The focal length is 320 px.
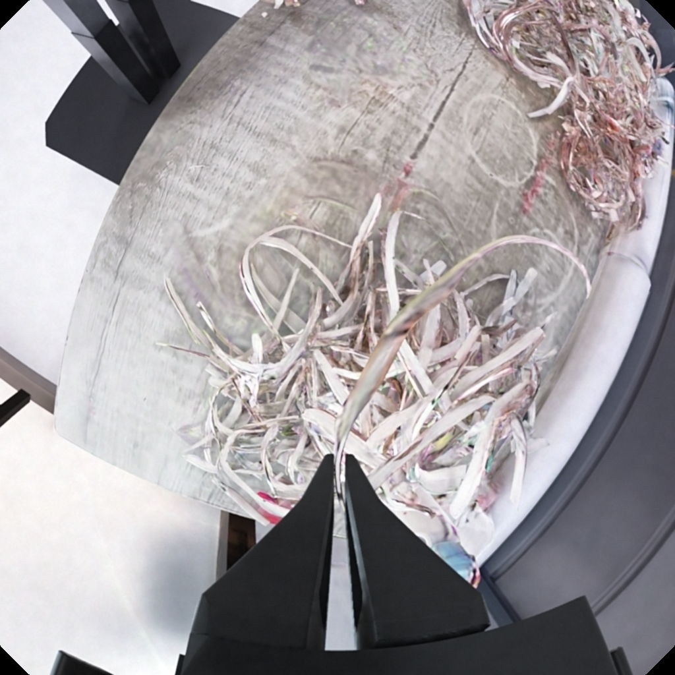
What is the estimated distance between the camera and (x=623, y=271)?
0.987 ft

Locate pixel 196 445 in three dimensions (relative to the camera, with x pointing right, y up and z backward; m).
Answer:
(-0.143, -0.109, -0.285)

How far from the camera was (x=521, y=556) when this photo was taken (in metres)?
0.330

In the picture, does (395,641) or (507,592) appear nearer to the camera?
(395,641)

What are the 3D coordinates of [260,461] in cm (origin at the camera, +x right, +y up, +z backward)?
(-7.7, -12.5, -29.3)

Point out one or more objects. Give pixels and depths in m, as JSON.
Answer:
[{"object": "long flat strip", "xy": [456, 412], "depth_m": 0.162}]

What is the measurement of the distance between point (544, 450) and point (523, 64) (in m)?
0.497

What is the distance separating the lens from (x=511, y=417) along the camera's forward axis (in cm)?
17.5

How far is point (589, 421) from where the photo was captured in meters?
0.315

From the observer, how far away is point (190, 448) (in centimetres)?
28.4

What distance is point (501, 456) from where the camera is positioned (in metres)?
0.375

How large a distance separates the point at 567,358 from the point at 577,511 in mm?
216

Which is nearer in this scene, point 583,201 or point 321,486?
point 321,486

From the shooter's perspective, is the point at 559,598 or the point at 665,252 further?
the point at 665,252

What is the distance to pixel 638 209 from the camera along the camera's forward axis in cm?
28.5

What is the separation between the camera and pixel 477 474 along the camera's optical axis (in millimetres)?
161

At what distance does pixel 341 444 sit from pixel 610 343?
1.343 feet

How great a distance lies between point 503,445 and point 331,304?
322 millimetres
